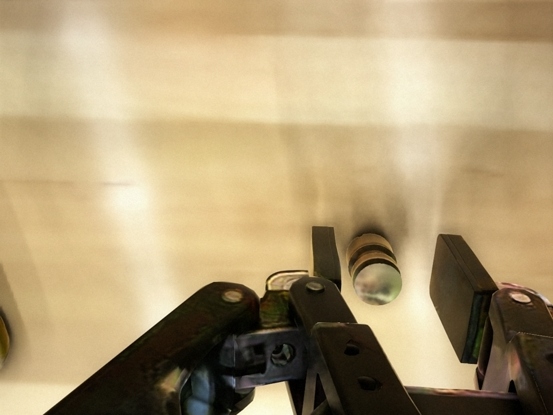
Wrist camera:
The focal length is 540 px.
Taking depth into account, the spot at pixel (59,242) and the spot at pixel (547,291) are 17.0 centimeters apart.
From the viewpoint of this photo, the spot at pixel (505,298) is 12.1 centimeters away.
Along the camera's viewing axis, the spot at pixel (337,88) is 16.5 centimeters out.
The actual distance between the spot at pixel (366,132) and the spot at pixel (360,58) is close to 2.3 centimeters.
